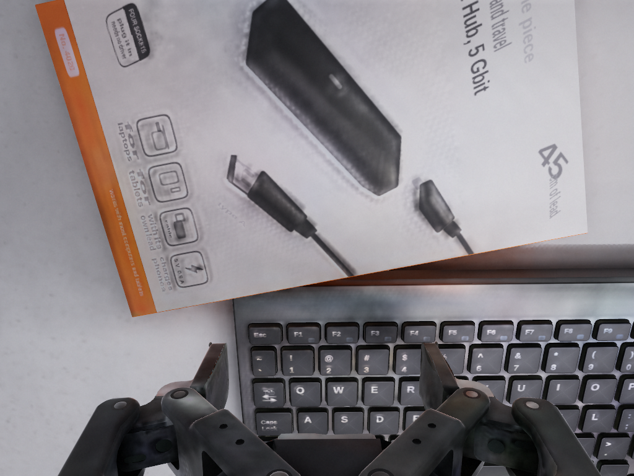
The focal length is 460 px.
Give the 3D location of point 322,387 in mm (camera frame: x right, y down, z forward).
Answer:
(3, 76, 237)

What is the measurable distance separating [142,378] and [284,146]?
0.16 meters

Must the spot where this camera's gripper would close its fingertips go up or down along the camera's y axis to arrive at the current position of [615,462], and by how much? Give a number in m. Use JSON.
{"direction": "down", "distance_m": 0.069}

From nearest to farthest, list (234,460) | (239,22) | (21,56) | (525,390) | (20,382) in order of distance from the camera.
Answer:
1. (234,460)
2. (239,22)
3. (21,56)
4. (525,390)
5. (20,382)

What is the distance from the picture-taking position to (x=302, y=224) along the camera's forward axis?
18.9 cm

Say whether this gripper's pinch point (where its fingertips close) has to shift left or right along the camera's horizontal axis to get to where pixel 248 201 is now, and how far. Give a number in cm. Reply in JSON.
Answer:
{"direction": "left", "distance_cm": 3.1}

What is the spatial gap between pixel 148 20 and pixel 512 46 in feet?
0.44

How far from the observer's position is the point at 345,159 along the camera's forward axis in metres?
0.18

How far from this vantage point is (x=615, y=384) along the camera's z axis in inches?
9.16

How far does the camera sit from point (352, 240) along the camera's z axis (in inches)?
7.51

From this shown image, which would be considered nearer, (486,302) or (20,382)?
(486,302)

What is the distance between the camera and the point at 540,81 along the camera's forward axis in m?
0.18

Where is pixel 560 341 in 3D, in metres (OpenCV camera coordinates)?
(0.119, 0.051, 0.227)

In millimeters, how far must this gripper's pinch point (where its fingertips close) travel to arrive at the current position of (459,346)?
67

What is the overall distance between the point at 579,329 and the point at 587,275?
0.03 metres

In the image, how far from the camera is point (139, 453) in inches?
5.96

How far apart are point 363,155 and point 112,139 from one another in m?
0.10

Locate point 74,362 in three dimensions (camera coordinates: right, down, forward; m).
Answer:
(-0.131, 0.067, 0.251)

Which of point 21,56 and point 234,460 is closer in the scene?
point 234,460

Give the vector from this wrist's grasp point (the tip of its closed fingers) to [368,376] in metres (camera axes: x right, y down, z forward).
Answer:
(0.023, 0.017, 0.017)

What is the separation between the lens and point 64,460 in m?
0.27

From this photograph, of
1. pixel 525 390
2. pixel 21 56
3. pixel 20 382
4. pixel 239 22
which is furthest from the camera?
pixel 20 382

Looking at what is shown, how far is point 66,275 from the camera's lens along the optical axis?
0.785ft

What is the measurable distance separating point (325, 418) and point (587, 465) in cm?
13.7

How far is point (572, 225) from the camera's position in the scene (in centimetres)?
18.9

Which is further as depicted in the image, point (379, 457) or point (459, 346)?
point (459, 346)

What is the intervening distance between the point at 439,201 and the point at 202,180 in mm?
95
